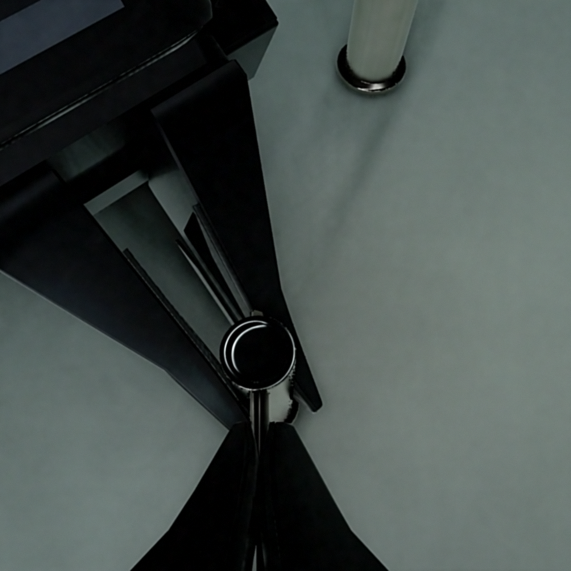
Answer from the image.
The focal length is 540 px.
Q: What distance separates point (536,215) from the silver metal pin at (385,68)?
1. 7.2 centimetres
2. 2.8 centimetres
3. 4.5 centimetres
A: 1
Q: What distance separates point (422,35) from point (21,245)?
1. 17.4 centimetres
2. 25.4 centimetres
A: 1
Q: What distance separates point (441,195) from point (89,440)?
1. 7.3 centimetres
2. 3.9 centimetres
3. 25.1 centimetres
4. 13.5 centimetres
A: 4
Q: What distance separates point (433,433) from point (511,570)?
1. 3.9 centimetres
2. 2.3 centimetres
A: 1
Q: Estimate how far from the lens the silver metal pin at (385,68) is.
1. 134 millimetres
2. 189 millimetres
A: 2
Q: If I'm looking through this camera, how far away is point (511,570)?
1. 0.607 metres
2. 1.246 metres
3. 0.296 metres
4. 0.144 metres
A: 4
